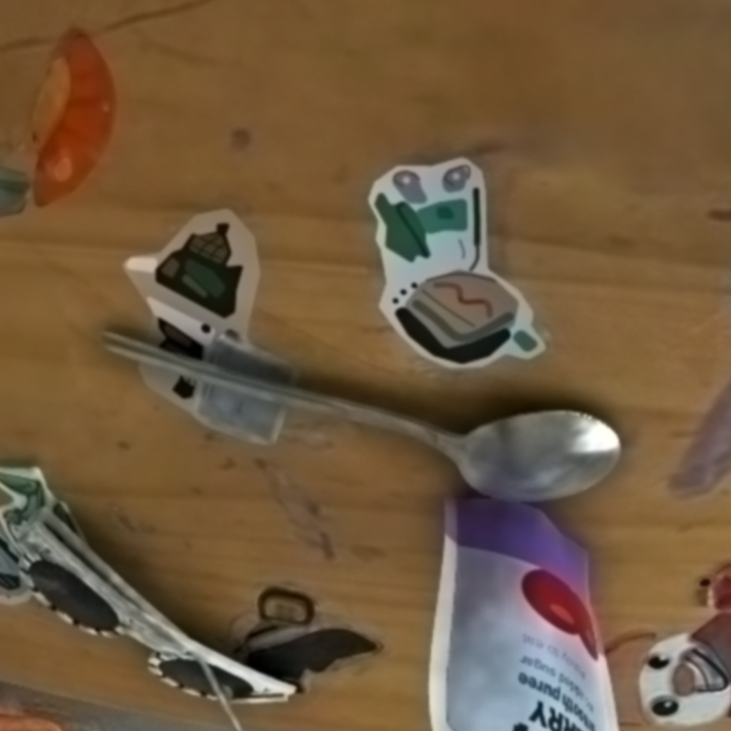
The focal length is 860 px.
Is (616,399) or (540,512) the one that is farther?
(540,512)

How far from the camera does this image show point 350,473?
0.270m

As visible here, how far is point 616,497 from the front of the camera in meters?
0.259

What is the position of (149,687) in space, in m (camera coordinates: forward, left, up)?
(0.359, 0.100, -0.142)

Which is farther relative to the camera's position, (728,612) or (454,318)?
(728,612)

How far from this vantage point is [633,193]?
0.206m

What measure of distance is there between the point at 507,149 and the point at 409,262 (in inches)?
1.62

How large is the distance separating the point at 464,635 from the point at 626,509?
0.254ft

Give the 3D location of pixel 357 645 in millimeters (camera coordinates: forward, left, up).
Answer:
(317, 5, -107)

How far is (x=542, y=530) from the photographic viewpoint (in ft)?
0.850

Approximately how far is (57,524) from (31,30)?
0.561ft

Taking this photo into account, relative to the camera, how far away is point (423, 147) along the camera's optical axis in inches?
8.23

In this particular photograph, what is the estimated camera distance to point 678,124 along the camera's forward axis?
19.4 cm

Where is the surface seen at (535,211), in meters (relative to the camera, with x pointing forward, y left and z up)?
(0.213, -0.043, 0.039)

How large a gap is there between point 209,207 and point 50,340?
0.249ft

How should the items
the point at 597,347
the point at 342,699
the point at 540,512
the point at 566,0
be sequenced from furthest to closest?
the point at 342,699 → the point at 540,512 → the point at 597,347 → the point at 566,0

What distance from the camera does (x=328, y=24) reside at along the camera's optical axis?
196 mm

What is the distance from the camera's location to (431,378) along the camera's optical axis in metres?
0.246

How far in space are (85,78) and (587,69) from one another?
13.1cm

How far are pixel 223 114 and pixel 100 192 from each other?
4.5cm

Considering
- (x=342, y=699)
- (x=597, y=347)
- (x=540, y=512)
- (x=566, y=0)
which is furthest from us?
(x=342, y=699)

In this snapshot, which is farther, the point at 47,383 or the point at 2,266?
the point at 47,383

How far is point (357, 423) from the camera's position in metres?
0.259
